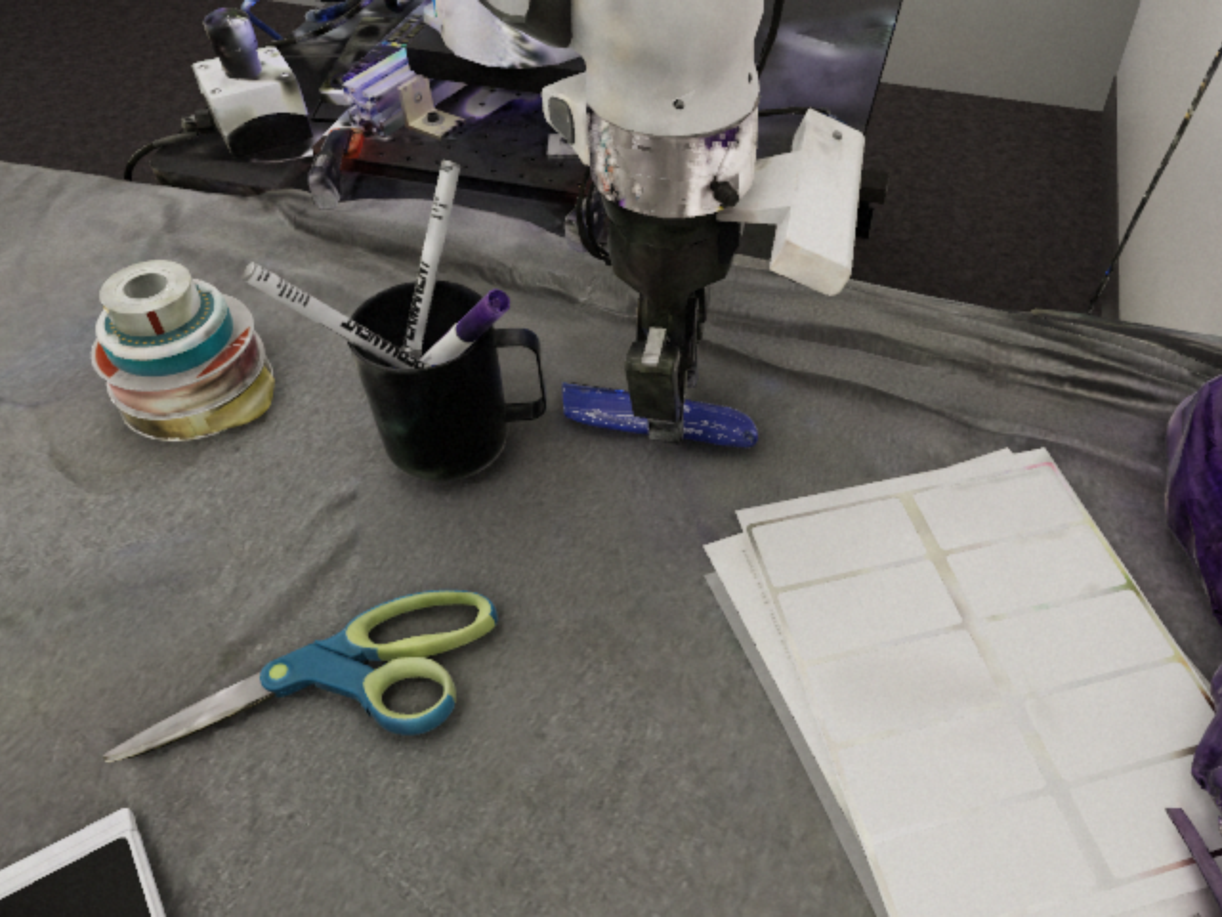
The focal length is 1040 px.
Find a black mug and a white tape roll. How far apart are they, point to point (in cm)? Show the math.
Black mug: at (443, 425), depth ≈ 61.4 cm
White tape roll: at (147, 291), depth ≈ 67.0 cm
Offset in the image plane ≈ 22.3 cm
Depth offset = 67.0 - 61.4 = 5.6 cm
Total distance = √(offset in the image plane² + depth offset²) = √(22.3² + 5.6²) = 23.0 cm
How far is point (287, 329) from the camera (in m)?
0.761
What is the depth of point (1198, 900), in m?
0.493
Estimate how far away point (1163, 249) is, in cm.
155.2
